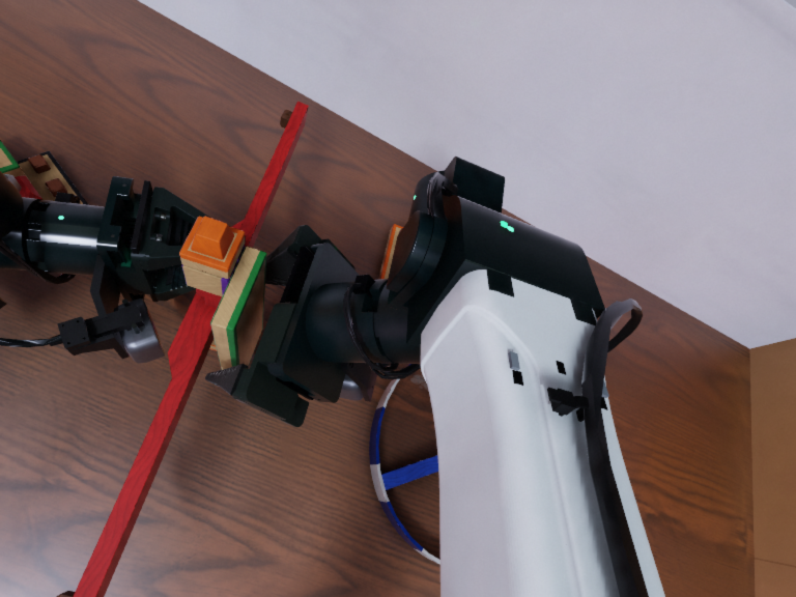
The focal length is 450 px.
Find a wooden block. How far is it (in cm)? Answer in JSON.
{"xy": [195, 275], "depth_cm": 30.6}
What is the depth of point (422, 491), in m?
0.500
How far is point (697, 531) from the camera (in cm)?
60.6
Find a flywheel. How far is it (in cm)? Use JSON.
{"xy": [399, 474], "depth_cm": 47.3}
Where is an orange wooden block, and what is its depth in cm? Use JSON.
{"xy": [218, 249], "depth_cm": 28.2}
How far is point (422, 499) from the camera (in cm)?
49.8
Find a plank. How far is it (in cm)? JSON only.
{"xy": [182, 351], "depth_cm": 33.8}
